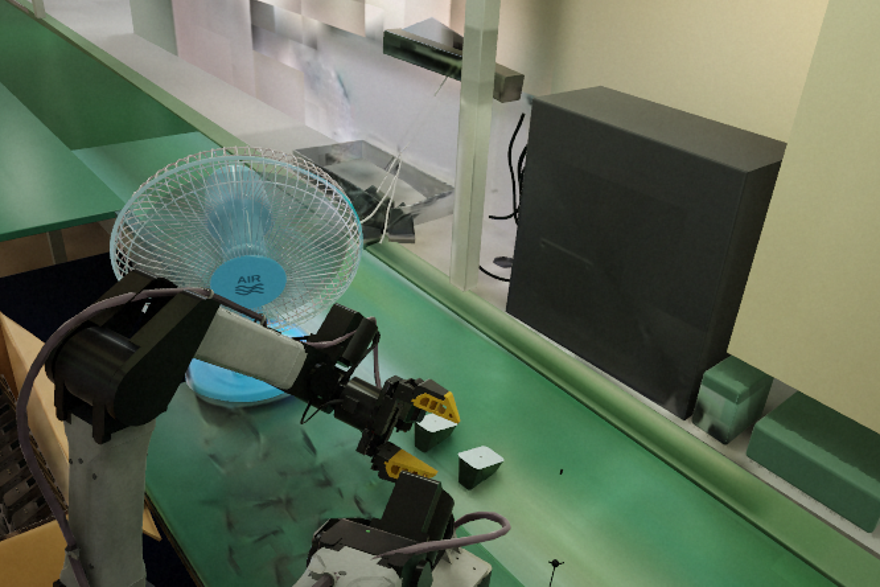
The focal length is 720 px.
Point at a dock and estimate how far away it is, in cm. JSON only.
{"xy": [469, 473], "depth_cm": 102.9}
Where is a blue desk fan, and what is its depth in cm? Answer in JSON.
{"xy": [279, 270], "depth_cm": 98.8}
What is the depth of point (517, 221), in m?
1.384
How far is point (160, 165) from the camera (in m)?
2.037
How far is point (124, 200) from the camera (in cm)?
182.0
